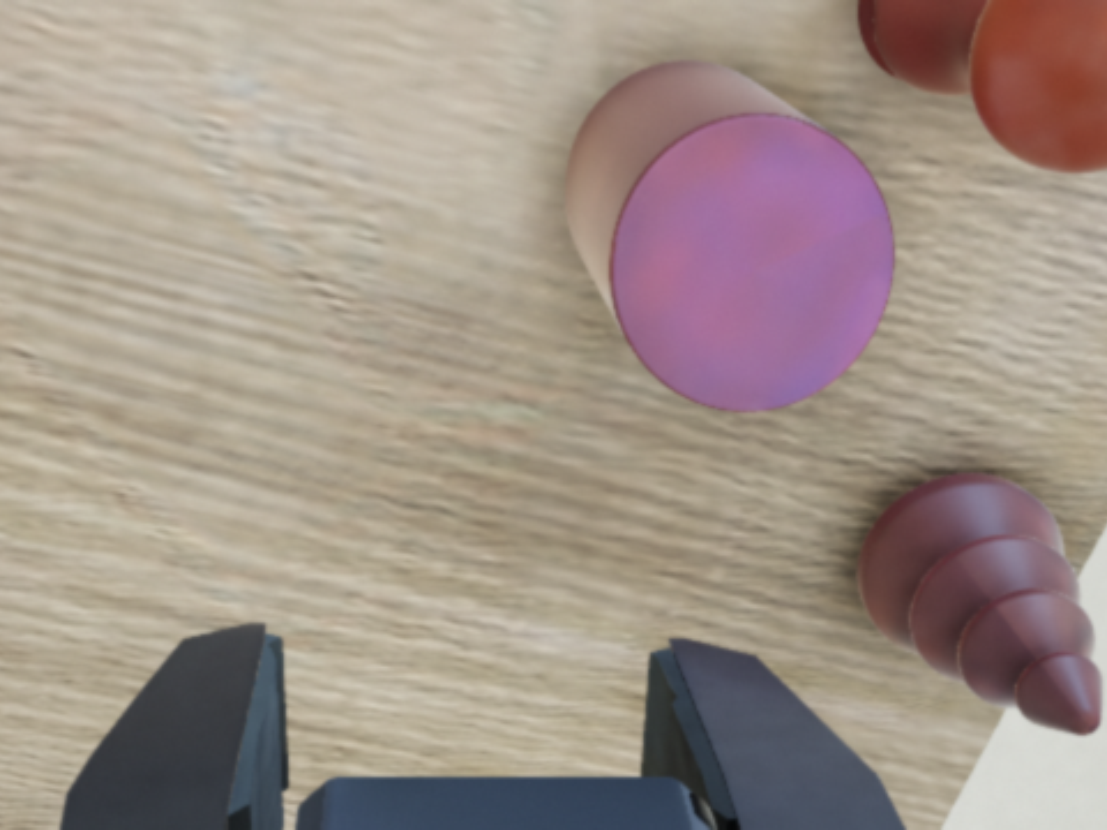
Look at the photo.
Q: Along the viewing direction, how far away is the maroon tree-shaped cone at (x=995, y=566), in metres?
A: approx. 0.218 metres
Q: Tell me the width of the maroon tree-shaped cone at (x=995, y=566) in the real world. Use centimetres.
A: approx. 3.9 centimetres
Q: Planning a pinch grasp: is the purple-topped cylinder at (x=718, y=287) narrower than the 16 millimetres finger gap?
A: no
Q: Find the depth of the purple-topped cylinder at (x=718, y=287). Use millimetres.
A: approx. 181 millimetres
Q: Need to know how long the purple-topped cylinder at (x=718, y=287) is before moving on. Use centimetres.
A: approx. 5.3 centimetres
